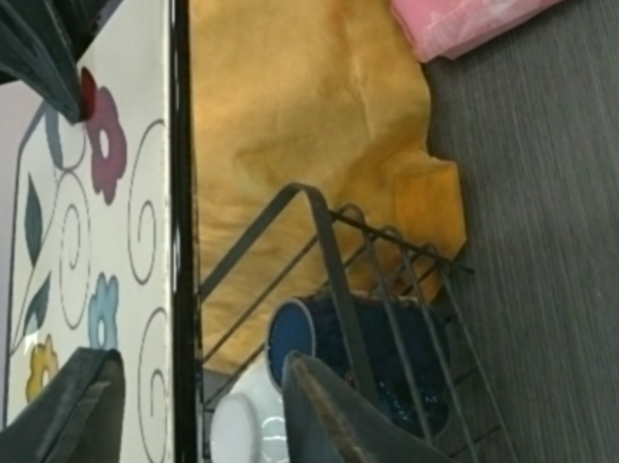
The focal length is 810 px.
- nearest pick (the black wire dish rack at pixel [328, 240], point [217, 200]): The black wire dish rack at pixel [328, 240].
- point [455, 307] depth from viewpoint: 46.1 centimeters.
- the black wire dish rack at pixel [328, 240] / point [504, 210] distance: 11.9 centimeters.
